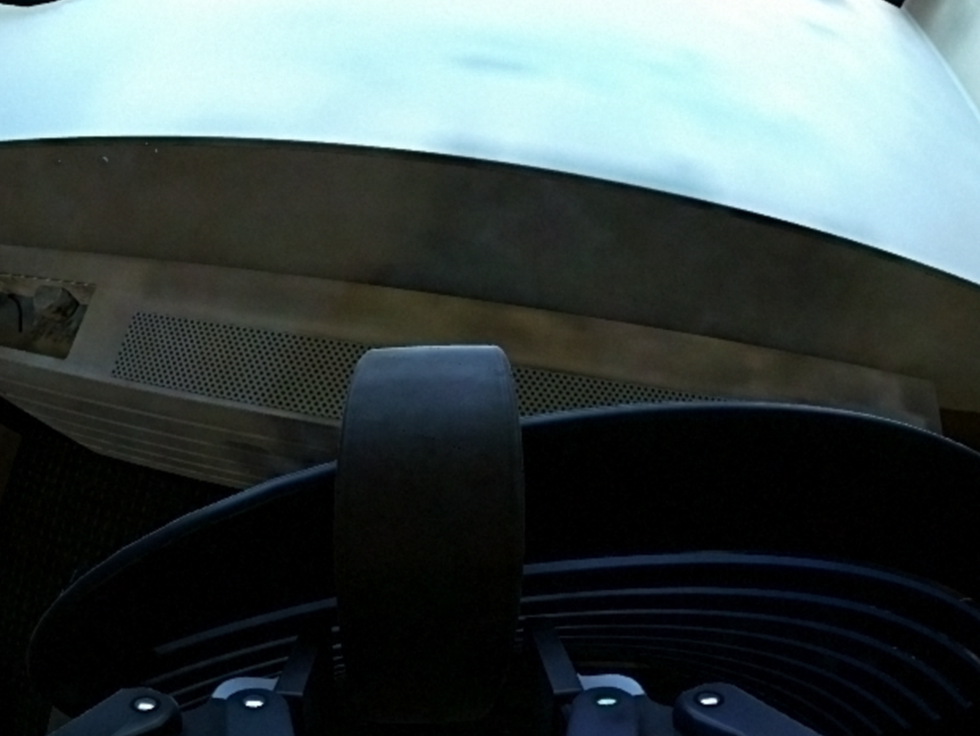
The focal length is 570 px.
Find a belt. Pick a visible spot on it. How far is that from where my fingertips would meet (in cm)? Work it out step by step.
Where the fingertips would meet: at (428, 652), depth: about 13.0 cm
Belt: at (394, 597), depth: about 10.4 cm
Forward = object depth - fingertip depth = 10.4 - 13.0 = -2.6 cm
Right of the fingertips: about -0.7 cm
Down from the fingertips: about -2.8 cm
Total distance = sqrt(forward^2 + right^2 + down^2) = sqrt((-2.6)^2 + (-0.7)^2 + (-2.8)^2) = 3.9 cm
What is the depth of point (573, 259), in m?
0.378
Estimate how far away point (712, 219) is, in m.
0.313
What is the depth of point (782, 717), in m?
0.067
